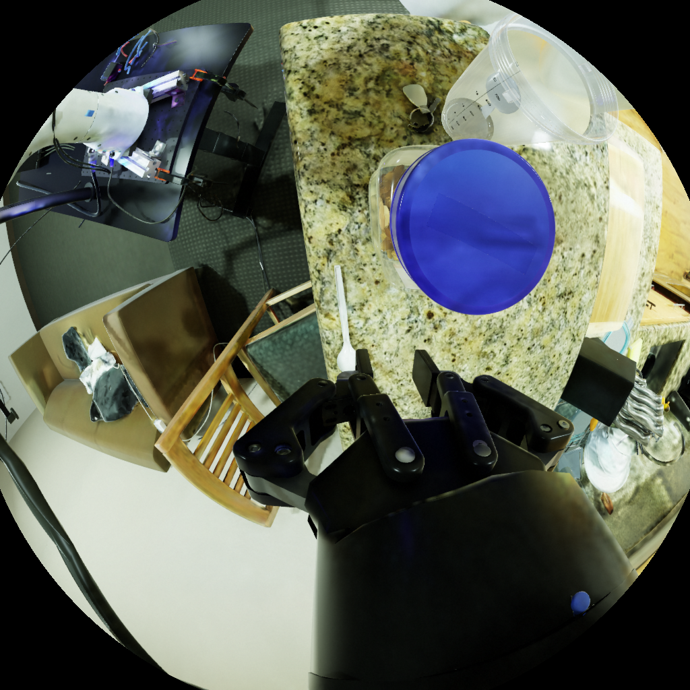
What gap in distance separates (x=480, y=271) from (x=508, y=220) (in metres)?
0.037

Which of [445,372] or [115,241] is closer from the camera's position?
[445,372]

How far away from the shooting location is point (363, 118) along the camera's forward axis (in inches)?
8.41

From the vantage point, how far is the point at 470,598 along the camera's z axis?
1.9cm

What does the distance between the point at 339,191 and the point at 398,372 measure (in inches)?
10.74

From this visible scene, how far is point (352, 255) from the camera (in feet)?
1.000

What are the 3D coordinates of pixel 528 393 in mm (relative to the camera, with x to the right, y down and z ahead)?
(364, 96, 415)

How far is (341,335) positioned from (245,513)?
0.663 metres

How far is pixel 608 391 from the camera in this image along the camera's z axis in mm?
336

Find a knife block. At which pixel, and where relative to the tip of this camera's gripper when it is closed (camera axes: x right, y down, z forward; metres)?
(598,374), offset (0.505, 0.050, 0.184)

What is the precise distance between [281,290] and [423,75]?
4.101 ft

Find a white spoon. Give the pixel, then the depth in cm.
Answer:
[346, 358], 37.0 cm

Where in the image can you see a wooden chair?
(292,350)

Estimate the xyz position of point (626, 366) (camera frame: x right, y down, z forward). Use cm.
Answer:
(61.6, 4.8, 31.8)

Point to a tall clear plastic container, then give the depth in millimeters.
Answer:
[480, 98], 107 millimeters

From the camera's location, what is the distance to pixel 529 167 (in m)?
0.099

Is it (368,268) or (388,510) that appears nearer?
(388,510)

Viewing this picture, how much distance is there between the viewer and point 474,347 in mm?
366

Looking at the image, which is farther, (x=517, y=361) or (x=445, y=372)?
(x=517, y=361)

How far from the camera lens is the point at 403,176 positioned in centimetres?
12.8

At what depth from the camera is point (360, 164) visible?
0.246 m
